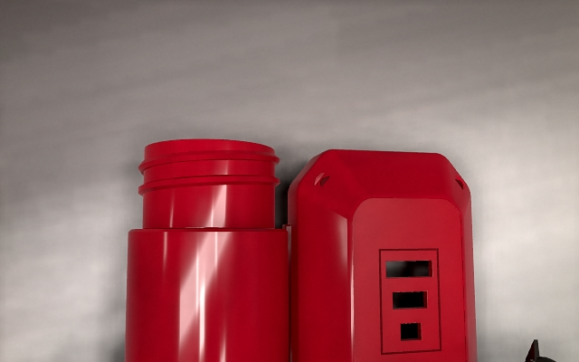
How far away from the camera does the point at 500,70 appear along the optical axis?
5.02 inches

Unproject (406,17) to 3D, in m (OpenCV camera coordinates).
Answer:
(0.030, -0.041, 0.129)

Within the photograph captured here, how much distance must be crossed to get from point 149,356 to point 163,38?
0.077m

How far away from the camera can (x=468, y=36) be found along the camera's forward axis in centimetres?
12.9

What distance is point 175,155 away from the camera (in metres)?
0.096

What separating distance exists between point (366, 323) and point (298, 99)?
0.188ft

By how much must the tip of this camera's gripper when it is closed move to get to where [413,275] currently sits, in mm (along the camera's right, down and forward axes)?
(30, -18, 21)

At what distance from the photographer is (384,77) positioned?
0.128m

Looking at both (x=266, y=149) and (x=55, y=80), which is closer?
(x=266, y=149)

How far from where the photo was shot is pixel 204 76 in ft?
0.419

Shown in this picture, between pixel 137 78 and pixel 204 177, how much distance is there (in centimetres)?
4.7

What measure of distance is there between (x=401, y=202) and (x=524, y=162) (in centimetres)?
4.3

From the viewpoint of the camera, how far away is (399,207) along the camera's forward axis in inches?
3.99

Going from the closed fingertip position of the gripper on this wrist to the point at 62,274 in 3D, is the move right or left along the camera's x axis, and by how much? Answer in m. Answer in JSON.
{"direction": "left", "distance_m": 0.054}

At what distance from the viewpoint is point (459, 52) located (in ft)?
0.420

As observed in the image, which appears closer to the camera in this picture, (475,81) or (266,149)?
(266,149)

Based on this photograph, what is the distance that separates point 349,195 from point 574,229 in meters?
0.062

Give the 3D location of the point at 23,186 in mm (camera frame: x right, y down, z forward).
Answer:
(-65, 1, 125)

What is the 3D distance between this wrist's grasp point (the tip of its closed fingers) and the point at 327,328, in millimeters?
14

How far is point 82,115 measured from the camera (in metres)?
0.127

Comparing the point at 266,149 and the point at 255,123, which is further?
the point at 255,123

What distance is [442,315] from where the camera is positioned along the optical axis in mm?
101

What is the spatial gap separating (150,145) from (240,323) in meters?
0.039

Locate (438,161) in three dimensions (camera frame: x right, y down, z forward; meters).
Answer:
(0.033, -0.004, 0.112)
